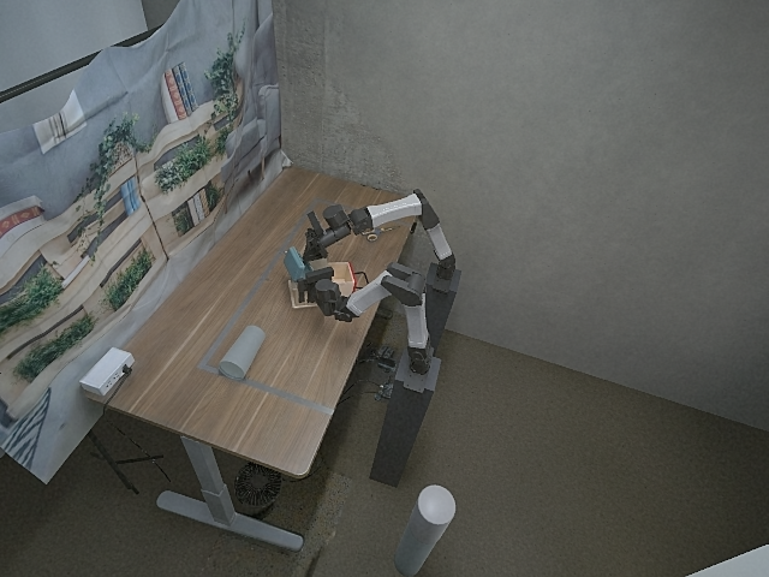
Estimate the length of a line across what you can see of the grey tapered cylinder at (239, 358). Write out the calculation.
True size ≈ 18.5 cm
Opposite edges: (226, 376), (261, 329)
Size in the image = √((261 − 226)² + (376 − 329)²) = 59 px
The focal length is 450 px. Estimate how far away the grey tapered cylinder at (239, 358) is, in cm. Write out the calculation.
Depth = focal length × true size / size in the image = 450 × 18.5 / 59 = 141.1 cm
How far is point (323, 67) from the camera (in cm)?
199.8
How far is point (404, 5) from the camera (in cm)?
174.4
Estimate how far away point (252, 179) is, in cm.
205.2
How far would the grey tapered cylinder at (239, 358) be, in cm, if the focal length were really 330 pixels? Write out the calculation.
Depth = focal length × true size / size in the image = 330 × 18.5 / 59 = 103.5 cm
